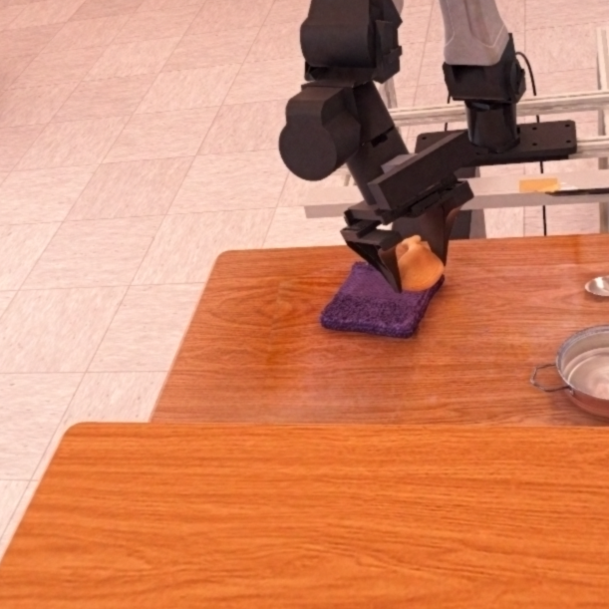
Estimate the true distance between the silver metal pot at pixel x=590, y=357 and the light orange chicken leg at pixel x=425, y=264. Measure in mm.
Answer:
177 millimeters.
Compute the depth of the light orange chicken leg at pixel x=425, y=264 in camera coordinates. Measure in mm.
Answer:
956 millimeters.
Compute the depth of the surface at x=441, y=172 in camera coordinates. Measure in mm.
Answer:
823 millimeters.
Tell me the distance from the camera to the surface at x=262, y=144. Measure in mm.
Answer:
2757 millimeters.
